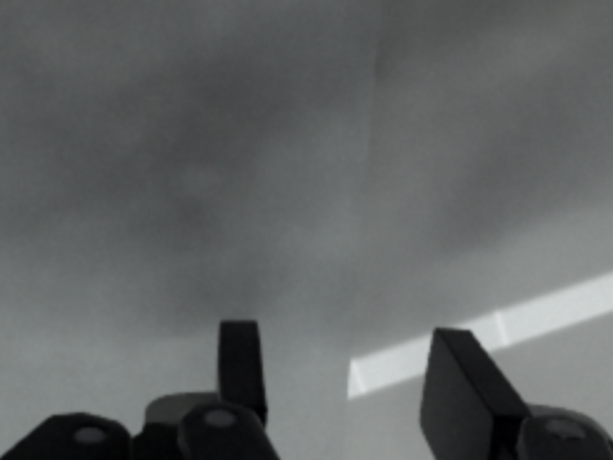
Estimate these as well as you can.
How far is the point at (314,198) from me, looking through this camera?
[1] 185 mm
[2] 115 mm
[1]

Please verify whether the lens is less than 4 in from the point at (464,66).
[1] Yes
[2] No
[2]

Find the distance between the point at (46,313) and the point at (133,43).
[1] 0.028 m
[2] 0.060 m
[2]

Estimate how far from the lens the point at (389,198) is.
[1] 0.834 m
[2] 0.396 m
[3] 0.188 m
[3]

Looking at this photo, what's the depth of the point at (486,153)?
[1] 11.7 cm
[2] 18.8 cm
[2]

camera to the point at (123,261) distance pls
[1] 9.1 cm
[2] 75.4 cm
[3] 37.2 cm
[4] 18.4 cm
[4]

